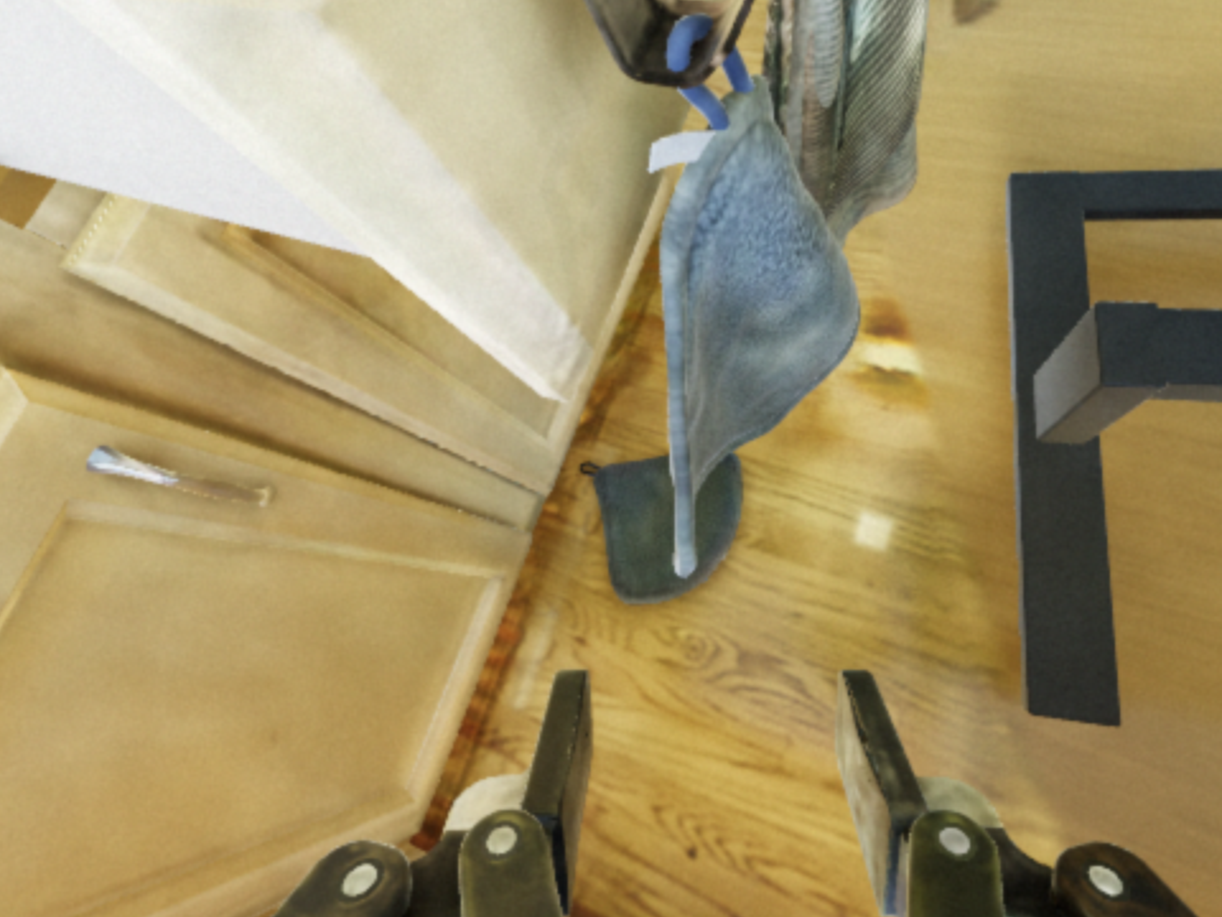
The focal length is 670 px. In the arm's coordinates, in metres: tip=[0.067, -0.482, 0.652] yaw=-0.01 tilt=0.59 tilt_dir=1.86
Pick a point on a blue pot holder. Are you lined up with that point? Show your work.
Blue pot holder: pixel (772, 284)
Spot straight below the gripper: (804, 637)
Offset right in the image ≈ 0.015 m, ignoring height (the point only appears left of the landing spot because of the viewpoint)
Offset up in the image ≈ 0.129 m
Image right, in the arm's axes = (cos(yaw), sin(yaw)) = (cos(-0.01), sin(-0.01)) = (1.000, -0.010)
Image up, in the arm's axes = (-sin(yaw), cos(yaw)) = (0.010, 1.000)
Move = offset right × image right + offset up × image up = 0.015 × (1.000, -0.010) + 0.129 × (0.010, 1.000) = (0.016, 0.129) m
New position = tip + move = (0.067, -0.482) + (0.016, 0.129) = (0.083, -0.353) m
Distance to move = √(0.016² + 0.129²) = 0.130 m
Lined up (within 0.02 m)? 0.130 ≥ 0.02, so no
